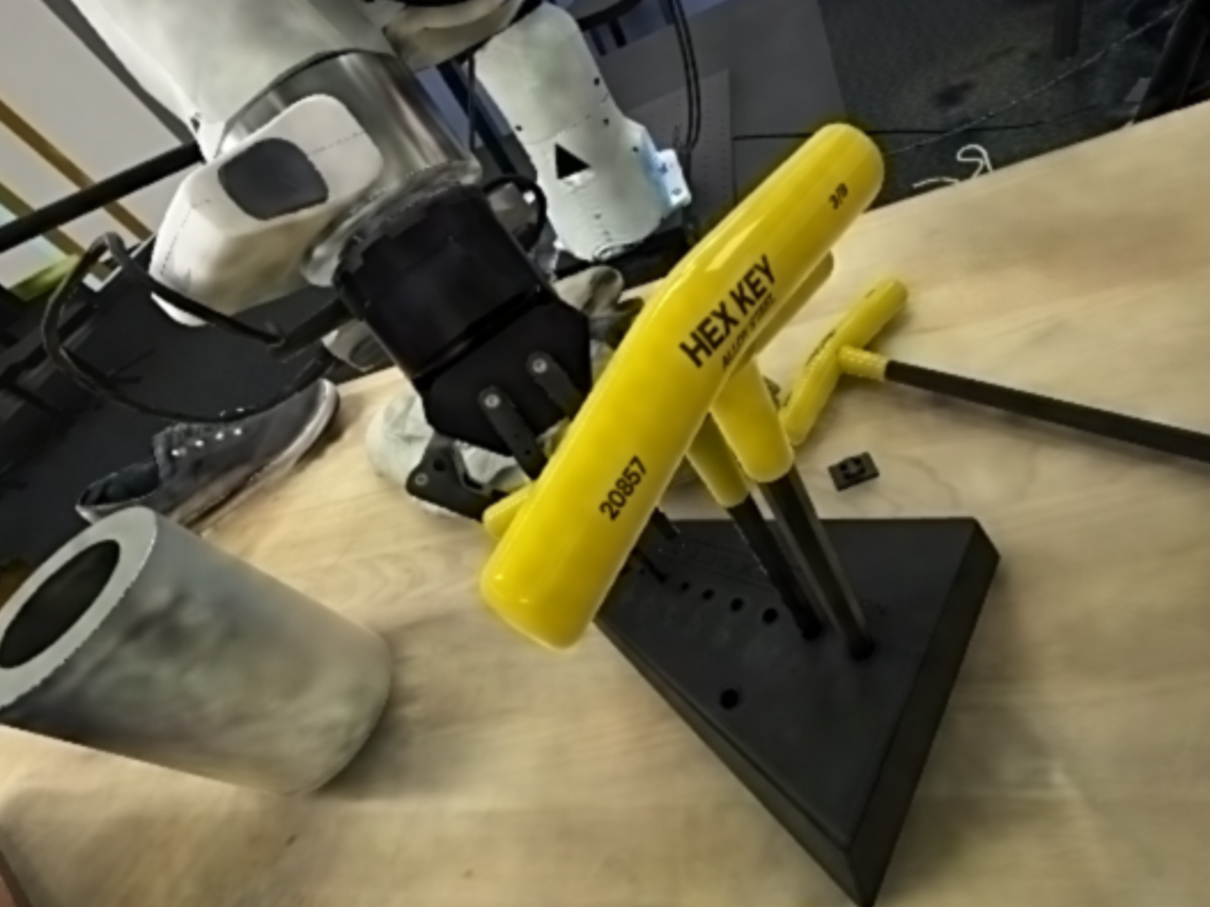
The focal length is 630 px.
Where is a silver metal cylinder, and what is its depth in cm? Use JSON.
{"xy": [92, 650], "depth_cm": 25.8}
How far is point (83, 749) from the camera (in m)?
0.463
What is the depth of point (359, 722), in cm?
36.0
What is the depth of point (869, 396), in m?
0.373
